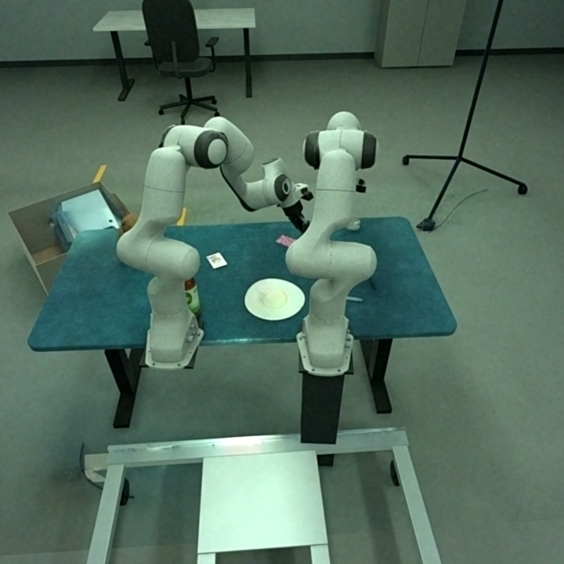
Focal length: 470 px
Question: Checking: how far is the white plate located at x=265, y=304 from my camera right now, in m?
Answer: roughly 1.69 m

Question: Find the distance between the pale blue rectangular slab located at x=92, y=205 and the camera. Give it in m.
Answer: roughly 3.00 m

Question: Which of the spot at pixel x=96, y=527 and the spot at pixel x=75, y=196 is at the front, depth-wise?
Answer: the spot at pixel x=96, y=527

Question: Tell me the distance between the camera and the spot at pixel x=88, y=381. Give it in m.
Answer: roughly 2.32 m

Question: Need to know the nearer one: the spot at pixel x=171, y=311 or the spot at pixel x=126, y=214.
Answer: the spot at pixel x=171, y=311

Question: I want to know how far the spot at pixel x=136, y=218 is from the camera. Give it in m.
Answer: roughly 1.80 m

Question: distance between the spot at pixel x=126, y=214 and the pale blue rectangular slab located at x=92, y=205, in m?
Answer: roughly 1.35 m

